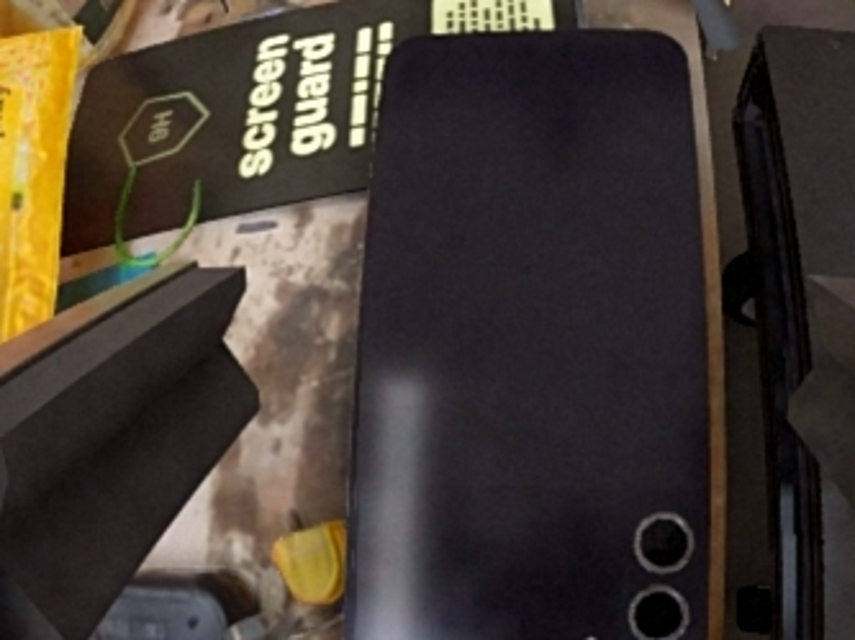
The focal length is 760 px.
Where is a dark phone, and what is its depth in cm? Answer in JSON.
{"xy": [591, 389], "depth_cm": 15.0}
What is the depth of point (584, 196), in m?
0.16
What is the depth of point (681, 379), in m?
0.15
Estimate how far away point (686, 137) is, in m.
0.16
